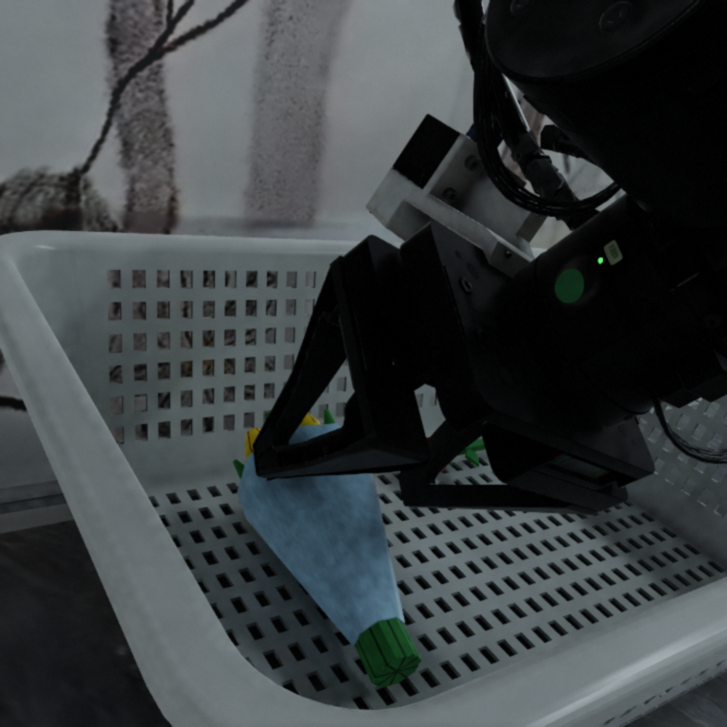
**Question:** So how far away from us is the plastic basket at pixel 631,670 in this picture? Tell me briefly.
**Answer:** Maybe 14 centimeters.

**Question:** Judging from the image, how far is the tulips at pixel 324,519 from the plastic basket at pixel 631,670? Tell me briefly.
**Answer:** About 14 centimeters, straight-line.

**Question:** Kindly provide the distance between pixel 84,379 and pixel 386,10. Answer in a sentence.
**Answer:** The distance is about 24 centimeters.

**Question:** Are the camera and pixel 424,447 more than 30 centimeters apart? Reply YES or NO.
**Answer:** NO

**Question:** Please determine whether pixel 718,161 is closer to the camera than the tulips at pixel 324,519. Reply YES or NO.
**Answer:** YES

